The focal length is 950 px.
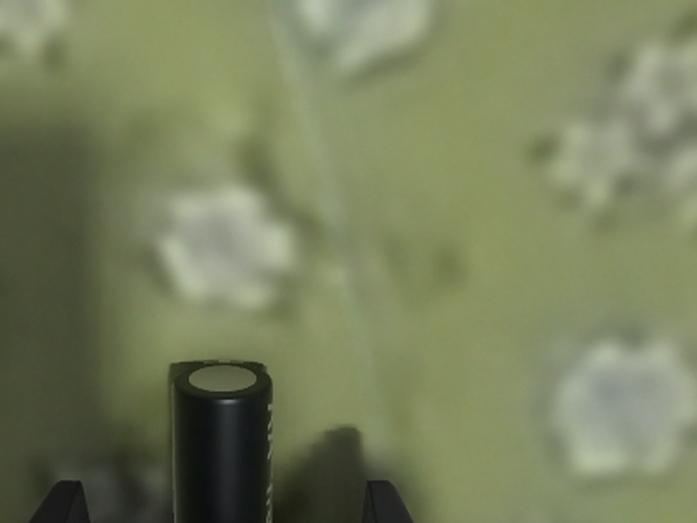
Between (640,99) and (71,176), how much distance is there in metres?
0.077

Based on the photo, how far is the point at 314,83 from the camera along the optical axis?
0.413ft

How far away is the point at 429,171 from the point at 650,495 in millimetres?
60

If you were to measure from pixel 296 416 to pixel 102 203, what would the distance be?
0.136 ft

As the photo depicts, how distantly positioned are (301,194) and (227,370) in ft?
0.087

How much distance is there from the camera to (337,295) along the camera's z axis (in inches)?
5.27

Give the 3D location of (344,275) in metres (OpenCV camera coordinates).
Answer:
(-0.001, 0.002, 0.133)

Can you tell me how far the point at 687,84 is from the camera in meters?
0.131

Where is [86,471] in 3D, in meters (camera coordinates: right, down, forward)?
(-0.039, 0.031, 0.137)

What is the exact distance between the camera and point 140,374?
0.134 m

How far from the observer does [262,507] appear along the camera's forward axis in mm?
129

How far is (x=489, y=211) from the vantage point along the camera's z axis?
13.3 cm

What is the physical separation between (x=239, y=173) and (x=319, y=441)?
0.041 m

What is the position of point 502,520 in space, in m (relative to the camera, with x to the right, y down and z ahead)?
(0.023, 0.039, 0.145)

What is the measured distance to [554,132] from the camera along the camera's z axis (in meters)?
0.131

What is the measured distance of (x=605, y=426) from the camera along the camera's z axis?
5.62 inches

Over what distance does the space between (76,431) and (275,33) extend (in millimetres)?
63

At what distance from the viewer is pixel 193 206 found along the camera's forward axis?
129 millimetres
